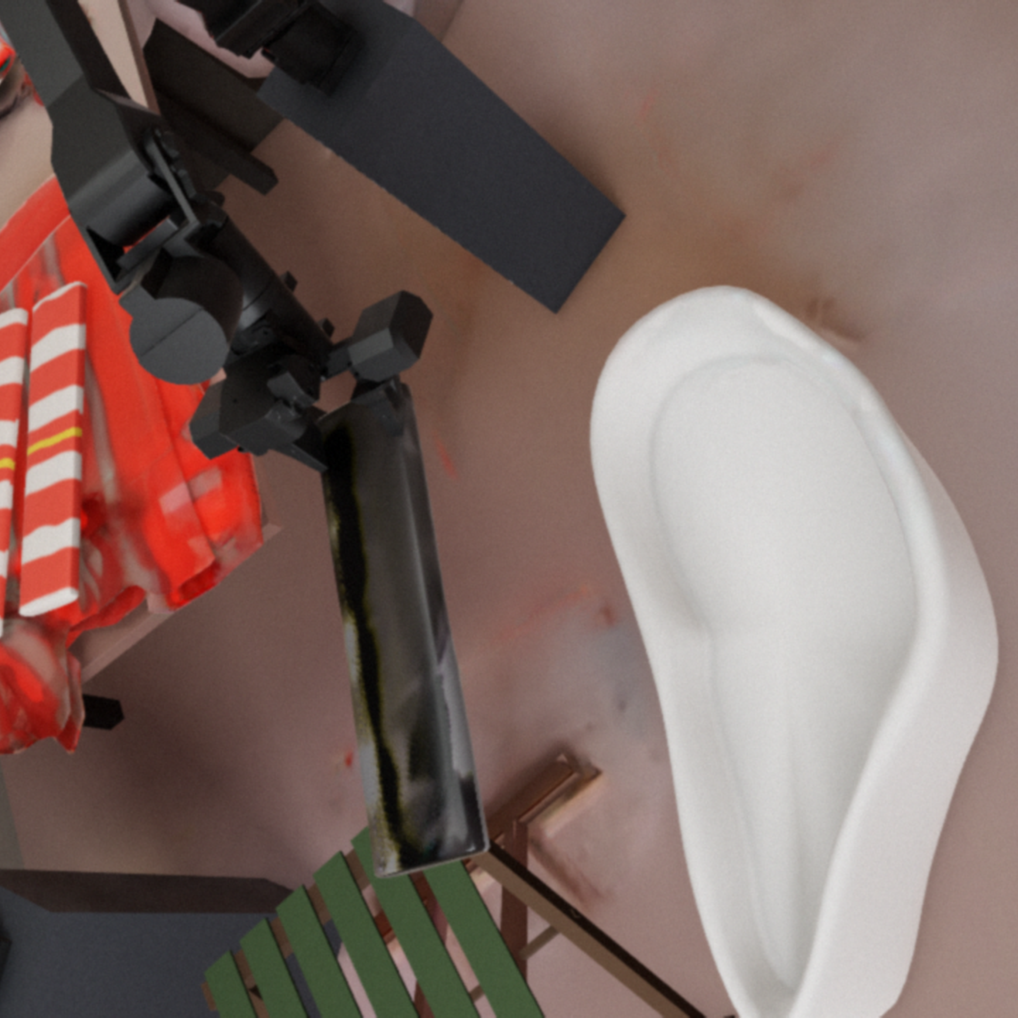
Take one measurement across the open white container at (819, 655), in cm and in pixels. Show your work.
Real size ≈ 59.9 cm
Endpoints: (732, 287), (900, 991)
Size in the image = √((900 − 732)² + (991 − 287)²) = 724 px
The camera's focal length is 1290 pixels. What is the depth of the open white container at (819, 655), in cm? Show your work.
Depth = focal length × real size ÷ size in the image = 1290 × 59.9 ÷ 724 = 106.7 cm
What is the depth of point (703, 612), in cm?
112.6
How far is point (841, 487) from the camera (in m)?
1.082
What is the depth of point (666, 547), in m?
1.161
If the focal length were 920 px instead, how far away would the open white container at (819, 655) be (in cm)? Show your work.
Depth = focal length × real size ÷ size in the image = 920 × 59.9 ÷ 724 = 76.1 cm
